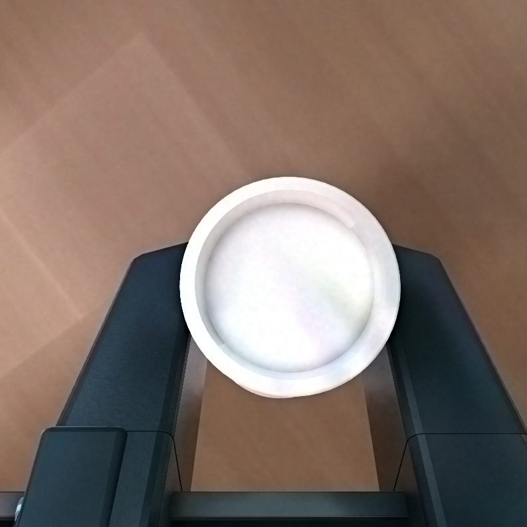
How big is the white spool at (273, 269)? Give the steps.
Real size ≈ 2.9 cm
Endpoints: (212, 208), (368, 365)
Size in pixels = sqrt((368 - 212)^2 + (365 - 208)^2) = 221 px
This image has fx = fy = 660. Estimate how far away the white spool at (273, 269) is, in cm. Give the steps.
Depth = focal length * real size / size in pixels = 660 * 2.9 / 221 = 8.7 cm
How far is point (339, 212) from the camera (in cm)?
9.3
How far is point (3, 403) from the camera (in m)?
0.191
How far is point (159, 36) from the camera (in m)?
0.162
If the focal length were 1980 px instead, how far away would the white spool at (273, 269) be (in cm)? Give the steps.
Depth = focal length * real size / size in pixels = 1980 * 2.9 / 221 = 26.0 cm
